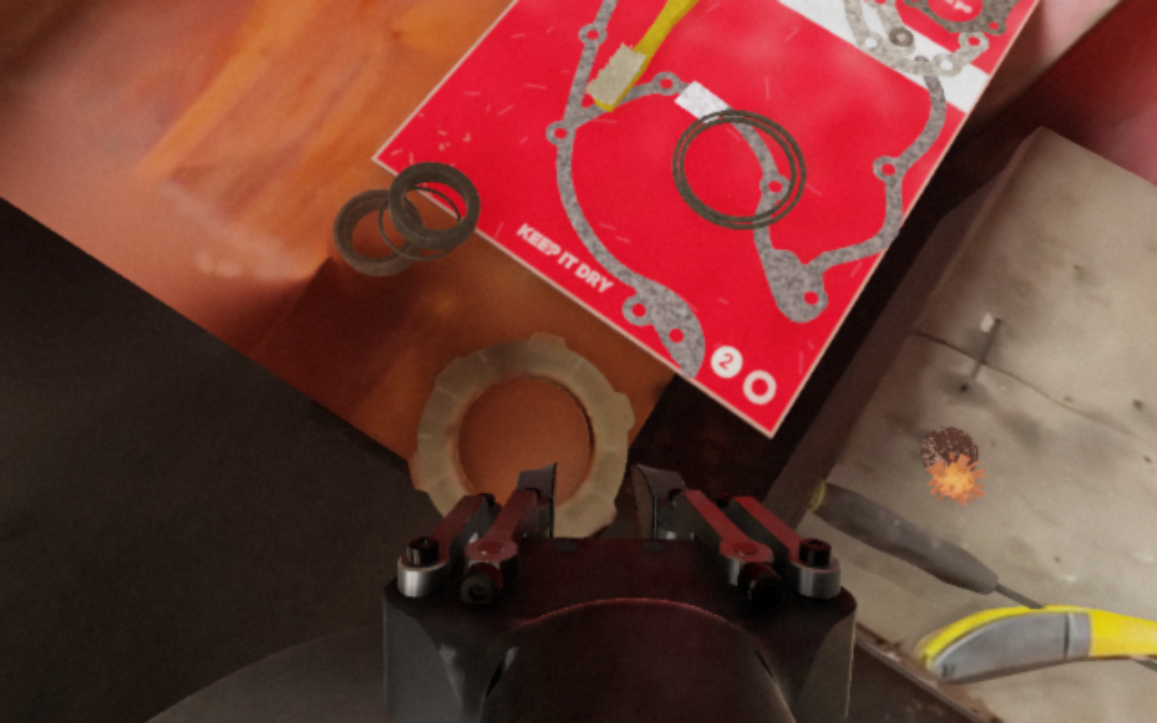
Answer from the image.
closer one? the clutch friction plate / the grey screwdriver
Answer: The clutch friction plate.
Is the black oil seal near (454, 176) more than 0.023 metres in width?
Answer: Yes.
